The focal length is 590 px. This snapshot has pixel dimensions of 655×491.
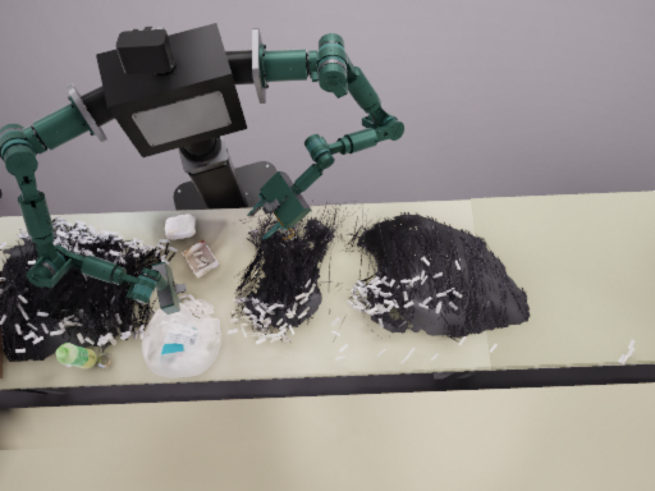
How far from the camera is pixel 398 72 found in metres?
3.185

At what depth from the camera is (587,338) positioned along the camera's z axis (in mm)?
1992

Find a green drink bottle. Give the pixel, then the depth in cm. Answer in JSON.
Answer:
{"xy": [76, 352], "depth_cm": 183.1}

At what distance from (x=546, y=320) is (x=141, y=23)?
8.730ft

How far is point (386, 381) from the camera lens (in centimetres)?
268.6

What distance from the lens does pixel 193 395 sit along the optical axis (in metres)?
2.680

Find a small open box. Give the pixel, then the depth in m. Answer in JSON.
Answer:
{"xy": [198, 246], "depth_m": 2.089}

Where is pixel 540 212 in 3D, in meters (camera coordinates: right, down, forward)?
(0.766, -0.117, 2.132)

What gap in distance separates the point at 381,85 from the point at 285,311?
1.648 m

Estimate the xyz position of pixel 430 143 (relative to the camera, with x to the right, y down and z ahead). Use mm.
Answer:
(530, -523, 3050)

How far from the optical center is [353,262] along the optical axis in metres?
2.086

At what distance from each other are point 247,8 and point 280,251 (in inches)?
73.56

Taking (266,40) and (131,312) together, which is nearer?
(131,312)

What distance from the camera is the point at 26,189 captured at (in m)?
1.530

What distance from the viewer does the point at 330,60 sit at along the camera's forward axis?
1553mm

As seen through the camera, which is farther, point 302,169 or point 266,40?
point 266,40

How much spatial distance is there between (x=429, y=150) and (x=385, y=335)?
1.343m

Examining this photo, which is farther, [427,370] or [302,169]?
[302,169]

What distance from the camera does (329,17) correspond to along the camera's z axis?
330.0 centimetres
